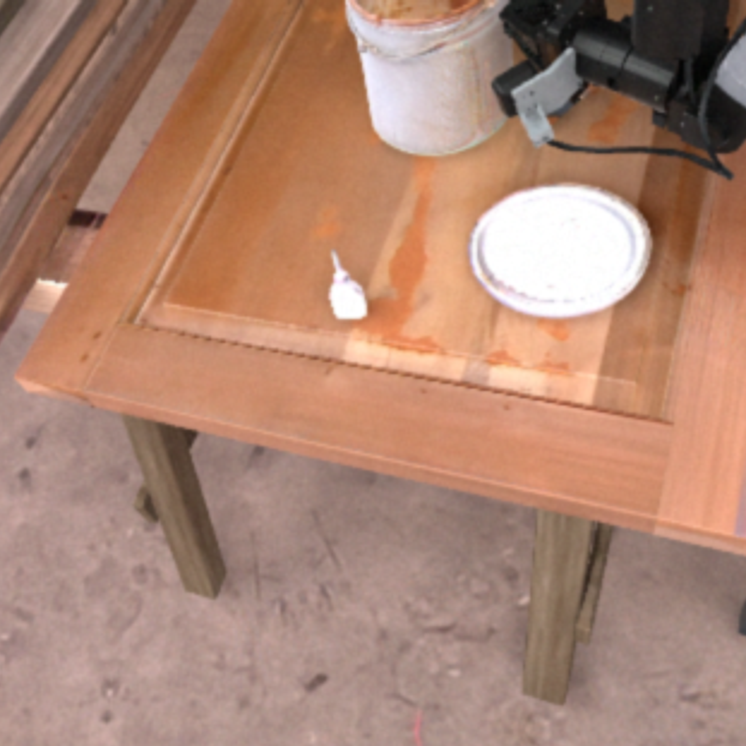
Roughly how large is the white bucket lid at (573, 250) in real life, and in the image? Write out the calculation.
True size ≈ 18.6 cm
Endpoints: (468, 250), (650, 250)
Size in the image = 650 − 468 = 182 px
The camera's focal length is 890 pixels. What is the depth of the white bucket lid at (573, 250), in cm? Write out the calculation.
Depth = focal length × true size / size in the image = 890 × 18.6 / 182 = 91.0 cm
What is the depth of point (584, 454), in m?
0.823
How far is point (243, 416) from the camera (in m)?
0.934
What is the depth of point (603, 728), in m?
1.431
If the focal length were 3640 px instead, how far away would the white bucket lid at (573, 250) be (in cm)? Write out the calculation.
Depth = focal length × true size / size in the image = 3640 × 18.6 / 182 = 372.0 cm
